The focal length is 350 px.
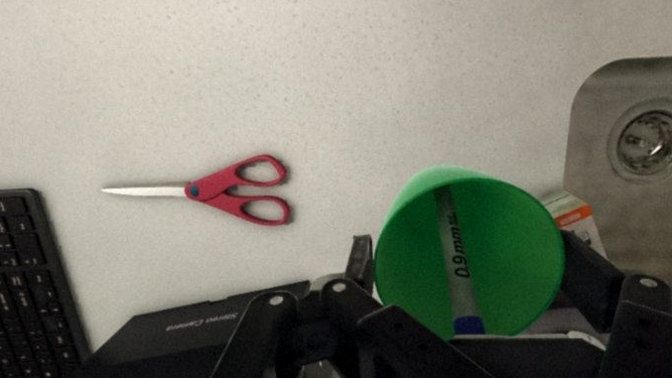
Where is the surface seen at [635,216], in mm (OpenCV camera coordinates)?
(427, 40, 442)

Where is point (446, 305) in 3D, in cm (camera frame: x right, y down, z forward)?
(5.7, 5.8, 17.1)

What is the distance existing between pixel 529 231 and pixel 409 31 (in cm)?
20.1

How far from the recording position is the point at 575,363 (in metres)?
0.07

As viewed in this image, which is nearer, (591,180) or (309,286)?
(309,286)

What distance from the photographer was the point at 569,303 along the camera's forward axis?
242 millimetres

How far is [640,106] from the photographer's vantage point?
401mm

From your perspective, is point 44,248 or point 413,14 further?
point 44,248

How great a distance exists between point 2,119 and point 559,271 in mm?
466

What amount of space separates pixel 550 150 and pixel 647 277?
0.23 metres

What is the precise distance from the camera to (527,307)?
0.14 metres

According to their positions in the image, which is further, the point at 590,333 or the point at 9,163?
the point at 9,163

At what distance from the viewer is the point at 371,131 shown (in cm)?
31.3

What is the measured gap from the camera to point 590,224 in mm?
265

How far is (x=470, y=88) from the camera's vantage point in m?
0.29

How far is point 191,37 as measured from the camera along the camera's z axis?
31.2 centimetres

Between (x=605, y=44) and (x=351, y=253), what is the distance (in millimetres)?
291

